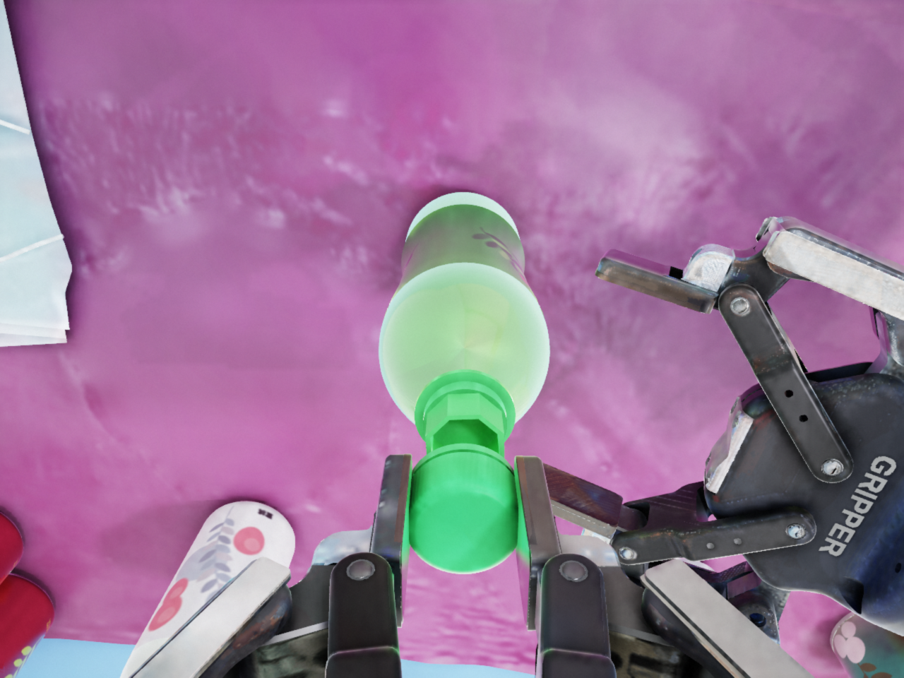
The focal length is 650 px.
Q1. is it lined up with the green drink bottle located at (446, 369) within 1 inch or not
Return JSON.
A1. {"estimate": true}

